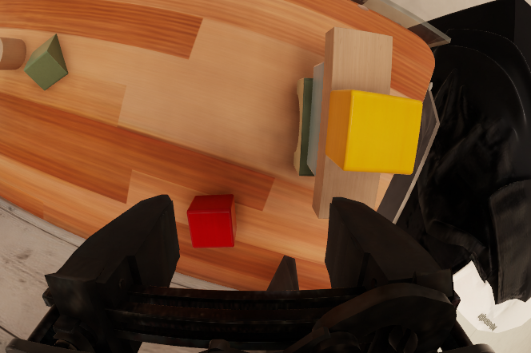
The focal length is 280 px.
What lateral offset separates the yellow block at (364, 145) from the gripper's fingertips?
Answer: My estimate is 4.0 cm to the right.
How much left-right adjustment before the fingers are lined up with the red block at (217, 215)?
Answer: 2.4 cm to the left.
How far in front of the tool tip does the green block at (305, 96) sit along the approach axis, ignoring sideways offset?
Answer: The green block at (305, 96): 8.0 cm.
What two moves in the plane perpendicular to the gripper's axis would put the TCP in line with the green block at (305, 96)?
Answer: The gripper should go 3.0 cm to the right and 4.2 cm up.
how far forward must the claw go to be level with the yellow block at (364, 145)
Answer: 0.7 cm in the pointing direction.
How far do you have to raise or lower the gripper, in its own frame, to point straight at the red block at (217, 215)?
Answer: Move the gripper 3.2 cm down.
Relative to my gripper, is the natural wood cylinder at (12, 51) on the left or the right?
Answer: That's left.
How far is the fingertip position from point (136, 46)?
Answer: 16.1 cm away.
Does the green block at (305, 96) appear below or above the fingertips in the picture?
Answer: In the picture, the green block at (305, 96) is above the fingertips.
